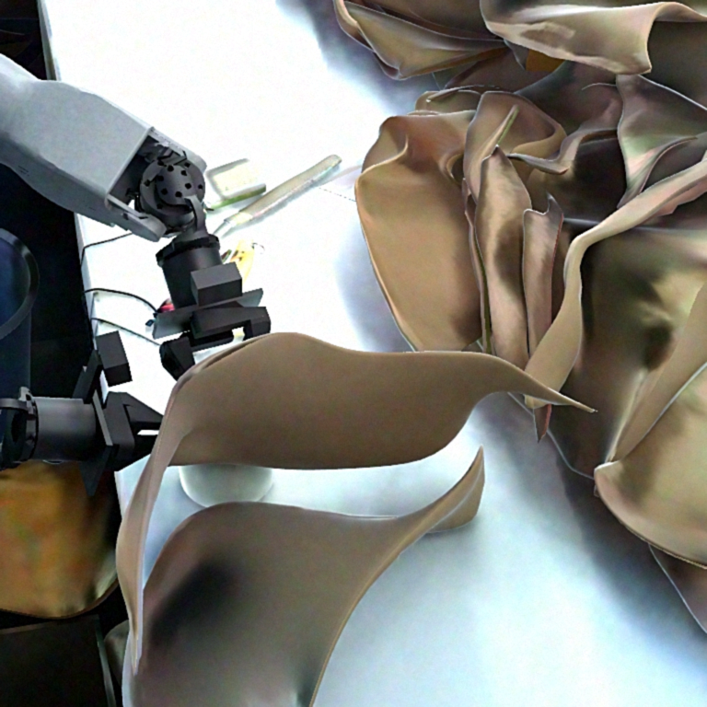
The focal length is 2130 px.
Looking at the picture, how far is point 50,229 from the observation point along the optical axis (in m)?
3.055

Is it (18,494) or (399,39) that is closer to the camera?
(18,494)

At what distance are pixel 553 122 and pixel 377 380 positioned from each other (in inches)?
16.20

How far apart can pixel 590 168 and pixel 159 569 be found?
0.578 metres

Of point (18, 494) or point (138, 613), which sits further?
point (18, 494)

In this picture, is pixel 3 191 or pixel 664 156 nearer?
pixel 664 156

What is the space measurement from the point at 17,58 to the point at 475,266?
102.4cm

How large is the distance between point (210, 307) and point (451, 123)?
0.412 m

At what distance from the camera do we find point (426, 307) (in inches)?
84.24

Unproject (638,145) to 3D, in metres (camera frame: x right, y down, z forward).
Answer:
(0.280, -0.204, 2.090)

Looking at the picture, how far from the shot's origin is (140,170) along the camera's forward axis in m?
2.086

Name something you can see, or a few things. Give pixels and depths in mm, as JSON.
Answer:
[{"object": "small block", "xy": [225, 185], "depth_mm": 2348}, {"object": "brown curved sheet", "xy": [258, 611], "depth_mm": 1851}]

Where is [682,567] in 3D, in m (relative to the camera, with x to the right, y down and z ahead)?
(0.301, 0.195, 1.945)

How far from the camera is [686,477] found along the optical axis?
189.4cm

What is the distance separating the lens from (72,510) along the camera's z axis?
2.233 meters

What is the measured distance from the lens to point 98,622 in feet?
7.108

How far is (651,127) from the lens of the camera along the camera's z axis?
6.926 ft

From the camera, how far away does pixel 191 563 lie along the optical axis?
75.43 inches
